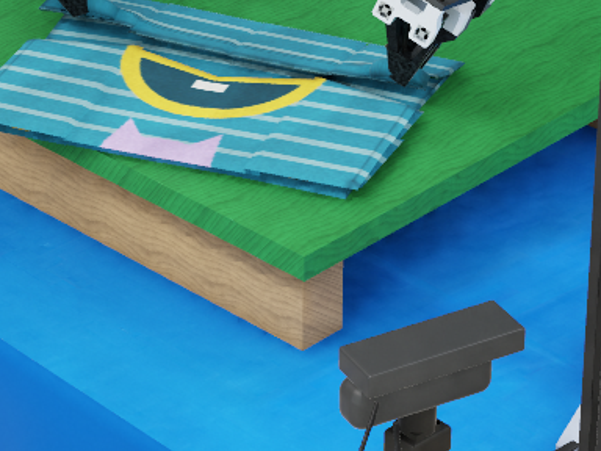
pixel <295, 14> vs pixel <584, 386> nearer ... pixel <584, 386>
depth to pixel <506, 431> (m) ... 2.0
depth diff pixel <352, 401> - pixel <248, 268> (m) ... -0.4
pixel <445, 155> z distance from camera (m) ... 2.1
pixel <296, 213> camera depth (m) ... 2.1
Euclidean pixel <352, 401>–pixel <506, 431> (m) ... 0.3
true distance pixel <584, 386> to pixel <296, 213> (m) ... 0.5
